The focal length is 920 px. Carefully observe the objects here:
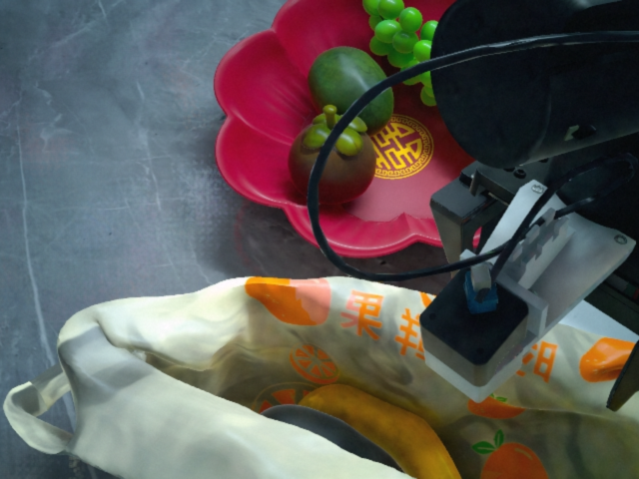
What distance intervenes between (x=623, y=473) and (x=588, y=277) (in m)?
0.194

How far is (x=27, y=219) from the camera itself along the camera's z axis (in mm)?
648

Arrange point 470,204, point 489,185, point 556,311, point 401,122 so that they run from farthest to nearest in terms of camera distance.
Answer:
point 401,122
point 470,204
point 489,185
point 556,311

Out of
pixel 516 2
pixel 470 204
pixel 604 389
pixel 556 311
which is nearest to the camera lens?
pixel 516 2

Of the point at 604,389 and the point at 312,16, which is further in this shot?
the point at 312,16

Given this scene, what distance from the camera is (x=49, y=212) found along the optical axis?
0.651 m

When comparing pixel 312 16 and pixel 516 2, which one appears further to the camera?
pixel 312 16

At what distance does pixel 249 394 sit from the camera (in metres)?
0.557

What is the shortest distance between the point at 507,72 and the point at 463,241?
5.91 inches

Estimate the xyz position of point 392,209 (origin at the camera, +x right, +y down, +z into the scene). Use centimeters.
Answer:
(5.1, -2.1, 63.4)

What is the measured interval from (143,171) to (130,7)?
17.5 cm

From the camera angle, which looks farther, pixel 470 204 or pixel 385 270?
pixel 385 270

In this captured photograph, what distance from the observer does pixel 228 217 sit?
2.103ft

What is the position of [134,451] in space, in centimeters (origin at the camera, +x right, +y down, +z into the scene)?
(-8.7, 10.0, 43.0)

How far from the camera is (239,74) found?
65.9cm

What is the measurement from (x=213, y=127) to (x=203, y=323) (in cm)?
23.4

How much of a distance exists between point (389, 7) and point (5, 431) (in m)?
0.385

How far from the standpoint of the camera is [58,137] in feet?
2.258

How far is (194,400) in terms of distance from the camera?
44.6cm

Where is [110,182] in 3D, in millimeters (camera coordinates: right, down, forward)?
(-151, -42, 663)

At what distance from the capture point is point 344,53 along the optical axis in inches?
25.34

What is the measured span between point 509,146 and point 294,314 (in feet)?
0.766

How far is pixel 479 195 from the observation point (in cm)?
43.6
